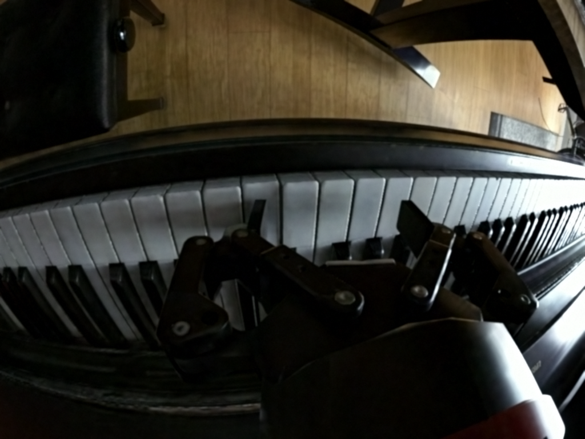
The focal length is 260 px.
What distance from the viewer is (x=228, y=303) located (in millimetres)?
191

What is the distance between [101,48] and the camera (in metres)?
0.265

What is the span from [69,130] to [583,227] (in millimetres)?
1122

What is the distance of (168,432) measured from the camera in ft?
0.449

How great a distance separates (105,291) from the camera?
16.2 cm

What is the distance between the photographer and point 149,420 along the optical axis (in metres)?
0.137

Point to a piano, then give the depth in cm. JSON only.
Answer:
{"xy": [19, 183], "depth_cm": 11.7}

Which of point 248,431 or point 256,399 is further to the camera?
point 256,399

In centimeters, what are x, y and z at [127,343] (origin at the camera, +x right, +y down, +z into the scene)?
(-15.8, 11.9, 19.0)

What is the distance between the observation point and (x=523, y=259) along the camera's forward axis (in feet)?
0.908

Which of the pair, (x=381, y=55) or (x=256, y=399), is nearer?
(x=256, y=399)

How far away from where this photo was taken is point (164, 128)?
0.606 ft

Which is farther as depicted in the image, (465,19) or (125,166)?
(465,19)

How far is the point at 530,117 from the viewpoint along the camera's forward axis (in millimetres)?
1055

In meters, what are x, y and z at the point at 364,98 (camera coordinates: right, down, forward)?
(0.267, -0.453, 0.859)

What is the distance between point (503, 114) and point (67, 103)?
1760mm

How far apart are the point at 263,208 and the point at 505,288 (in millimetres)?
125

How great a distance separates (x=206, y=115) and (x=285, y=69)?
1.011ft
